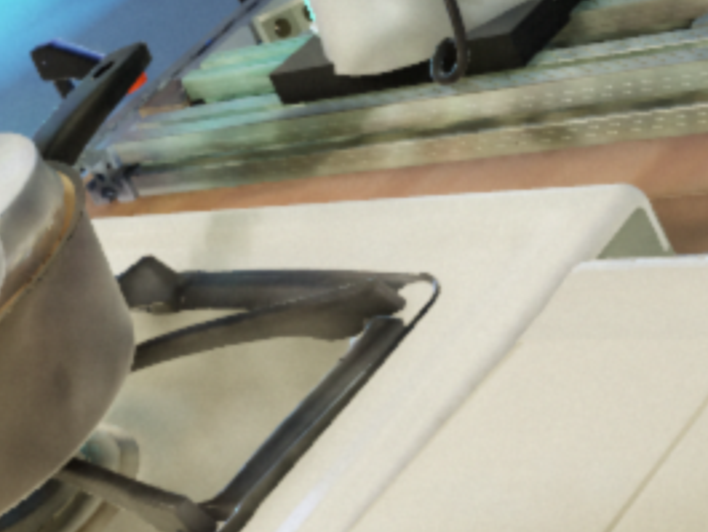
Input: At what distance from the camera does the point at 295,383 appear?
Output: Approx. 64.1cm.
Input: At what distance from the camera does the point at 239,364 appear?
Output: Approx. 66.4cm.
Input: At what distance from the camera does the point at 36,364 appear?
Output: Approx. 56.2cm.
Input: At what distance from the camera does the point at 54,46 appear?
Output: Approx. 123.6cm.
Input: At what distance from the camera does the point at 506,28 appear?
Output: Approx. 96.8cm.
